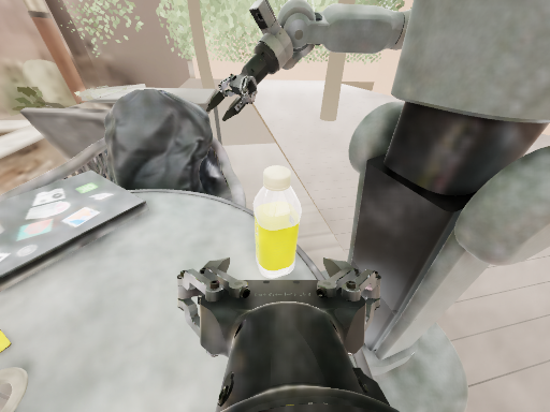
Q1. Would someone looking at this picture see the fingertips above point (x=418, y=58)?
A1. No.

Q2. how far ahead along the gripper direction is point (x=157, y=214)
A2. 22.7 centimeters.

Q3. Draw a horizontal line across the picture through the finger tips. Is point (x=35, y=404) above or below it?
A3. Below.

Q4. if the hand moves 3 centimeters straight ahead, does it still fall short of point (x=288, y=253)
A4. Yes.

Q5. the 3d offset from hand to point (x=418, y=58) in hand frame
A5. 16.1 centimeters right / 22.3 centimeters up / 0.8 centimeters forward.

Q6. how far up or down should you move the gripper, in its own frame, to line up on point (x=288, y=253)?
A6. 1.6 centimeters down.

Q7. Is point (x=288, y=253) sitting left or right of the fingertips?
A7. Right.

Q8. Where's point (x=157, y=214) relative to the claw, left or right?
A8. Left.

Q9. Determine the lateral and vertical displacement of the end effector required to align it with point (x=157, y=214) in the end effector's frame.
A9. 25.9 centimeters left / 2.5 centimeters up.

